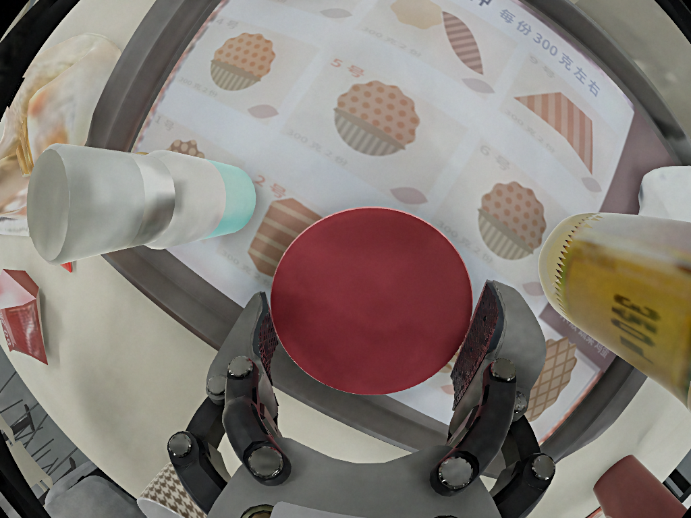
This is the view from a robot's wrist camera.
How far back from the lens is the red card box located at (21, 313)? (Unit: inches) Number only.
6.0
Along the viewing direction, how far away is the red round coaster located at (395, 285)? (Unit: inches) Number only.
4.8
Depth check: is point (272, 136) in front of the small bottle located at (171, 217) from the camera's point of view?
No
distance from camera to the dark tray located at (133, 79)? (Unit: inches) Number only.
4.9
